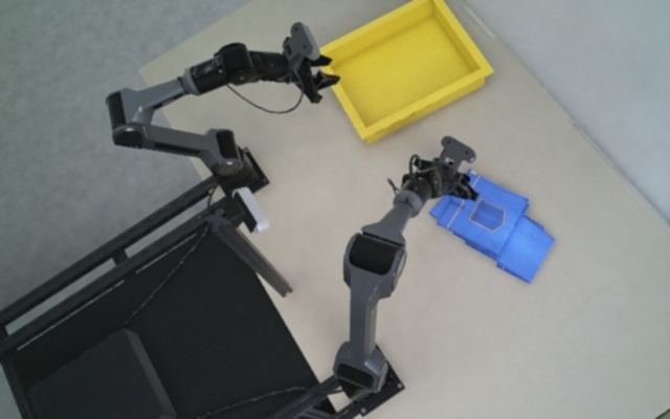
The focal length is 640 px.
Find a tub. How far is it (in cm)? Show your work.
Position in the image: (406, 79)
Edge pixels: (339, 99), (466, 33)
Size in the image = √((466 - 339)² + (99 - 33)²) = 143 px
Actual size ≈ 36.2 cm
Depth = focal length · actual size / size in the image = 640 · 36.2 / 143 = 162.0 cm
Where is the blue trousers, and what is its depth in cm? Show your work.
Position in the image: (507, 240)
Edge pixels: (477, 250), (517, 193)
Size in the image = √((517 - 477)² + (250 - 193)²) = 70 px
Actual size ≈ 16.5 cm
Depth = focal length · actual size / size in the image = 640 · 16.5 / 70 = 150.9 cm
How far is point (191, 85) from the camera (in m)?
1.206
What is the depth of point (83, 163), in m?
2.643
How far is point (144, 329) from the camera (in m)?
1.556
